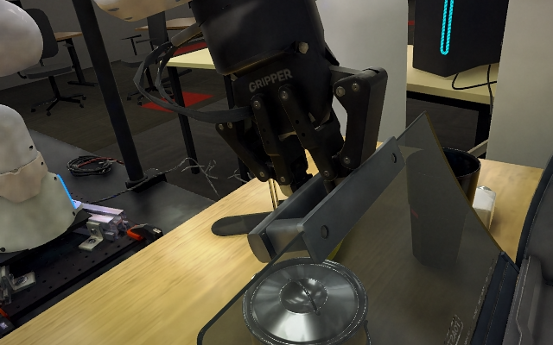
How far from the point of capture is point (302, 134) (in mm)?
250

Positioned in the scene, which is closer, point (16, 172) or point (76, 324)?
point (76, 324)

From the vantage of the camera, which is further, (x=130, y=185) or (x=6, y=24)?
(x=130, y=185)

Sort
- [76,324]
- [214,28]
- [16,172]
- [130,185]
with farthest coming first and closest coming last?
[130,185] > [16,172] > [76,324] > [214,28]

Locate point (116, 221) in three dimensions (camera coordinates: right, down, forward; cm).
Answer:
(-30.9, 9.4, 75.5)

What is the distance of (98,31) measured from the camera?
793 mm

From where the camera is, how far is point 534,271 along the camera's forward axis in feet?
1.074

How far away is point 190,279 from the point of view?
51.1cm

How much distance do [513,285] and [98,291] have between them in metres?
0.473

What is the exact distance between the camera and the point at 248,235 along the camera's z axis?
0.769ft

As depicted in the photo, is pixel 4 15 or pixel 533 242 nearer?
pixel 533 242

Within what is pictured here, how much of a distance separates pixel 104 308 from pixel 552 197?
487 mm

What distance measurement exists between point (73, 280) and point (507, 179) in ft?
2.418

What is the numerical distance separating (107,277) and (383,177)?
42.8cm

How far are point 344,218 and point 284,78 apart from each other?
3.75 inches

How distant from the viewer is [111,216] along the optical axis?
0.769 metres

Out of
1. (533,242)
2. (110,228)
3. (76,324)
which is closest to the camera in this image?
(533,242)

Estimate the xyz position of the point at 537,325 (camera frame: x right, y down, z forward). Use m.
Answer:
(0.203, 0.119, 0.305)

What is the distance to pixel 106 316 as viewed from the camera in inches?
18.46

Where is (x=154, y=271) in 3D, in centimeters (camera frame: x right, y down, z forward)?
(-16.7, 13.5, 53.5)

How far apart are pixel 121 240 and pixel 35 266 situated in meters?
0.150

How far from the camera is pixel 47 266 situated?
2.311ft

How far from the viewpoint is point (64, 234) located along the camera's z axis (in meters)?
0.722
